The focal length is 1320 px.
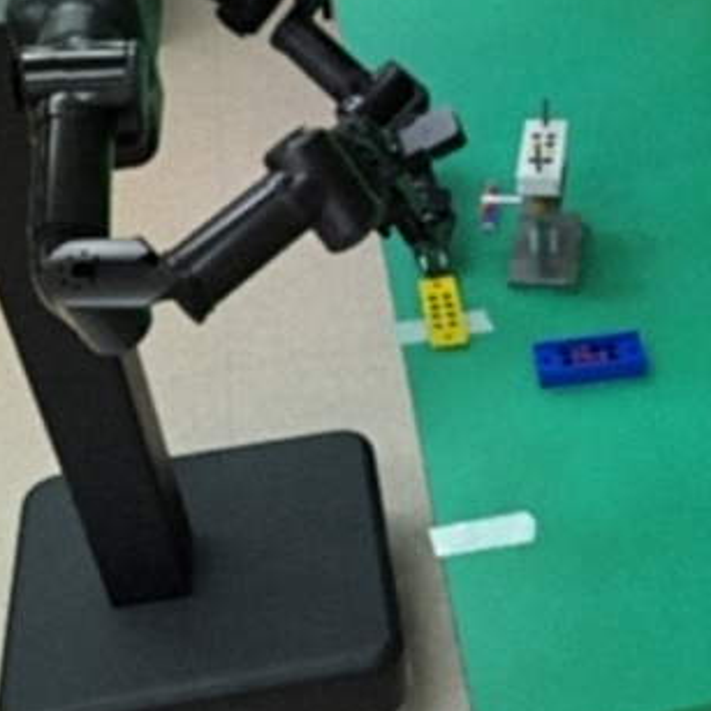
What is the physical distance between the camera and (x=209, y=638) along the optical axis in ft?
7.475

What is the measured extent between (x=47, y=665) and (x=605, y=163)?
1263 mm

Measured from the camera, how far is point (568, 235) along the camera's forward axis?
6.602 feet

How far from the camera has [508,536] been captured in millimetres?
1612

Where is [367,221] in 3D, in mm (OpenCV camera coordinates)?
(12, -141, 1382)

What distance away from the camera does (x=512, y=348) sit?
1.863 metres

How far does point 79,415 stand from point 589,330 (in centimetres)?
78.4

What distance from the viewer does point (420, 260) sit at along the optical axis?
1976 mm

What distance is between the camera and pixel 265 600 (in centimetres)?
232.2

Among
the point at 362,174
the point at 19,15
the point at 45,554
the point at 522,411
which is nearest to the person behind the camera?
the point at 362,174

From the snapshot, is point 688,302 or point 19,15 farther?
point 688,302

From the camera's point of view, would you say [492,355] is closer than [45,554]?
Yes

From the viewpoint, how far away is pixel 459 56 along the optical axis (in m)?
2.496

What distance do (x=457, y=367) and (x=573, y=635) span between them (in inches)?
18.74

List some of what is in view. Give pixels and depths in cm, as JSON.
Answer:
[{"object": "white tray", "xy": [526, 170], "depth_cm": 184.6}, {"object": "blue tray", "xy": [563, 374], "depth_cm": 177.7}]

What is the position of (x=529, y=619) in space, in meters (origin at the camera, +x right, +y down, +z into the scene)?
(0.200, 0.303, 1.518)

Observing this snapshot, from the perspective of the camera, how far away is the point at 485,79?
2.421m

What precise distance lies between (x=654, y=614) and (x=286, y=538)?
1034 mm
